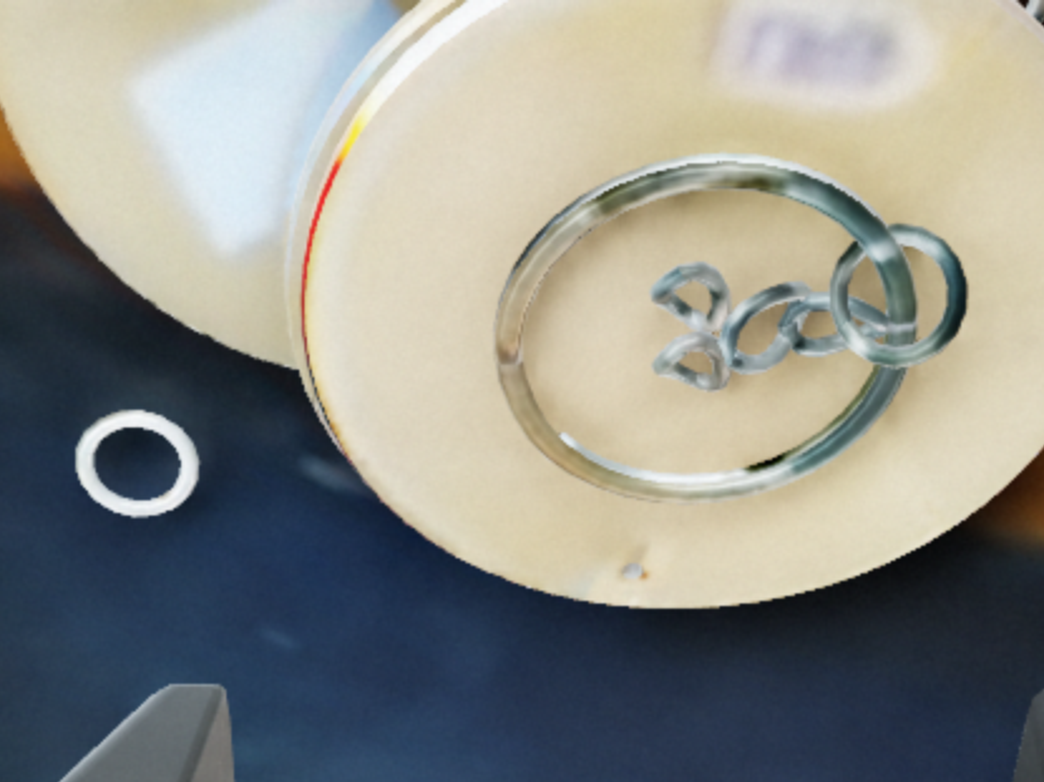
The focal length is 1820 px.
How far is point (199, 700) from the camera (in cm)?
7.7
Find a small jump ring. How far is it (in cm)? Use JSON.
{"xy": [187, 456], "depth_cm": 12.6}
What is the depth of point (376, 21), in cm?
10.9
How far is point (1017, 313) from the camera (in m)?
0.113
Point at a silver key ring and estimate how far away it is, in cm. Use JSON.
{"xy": [728, 169], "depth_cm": 10.4}
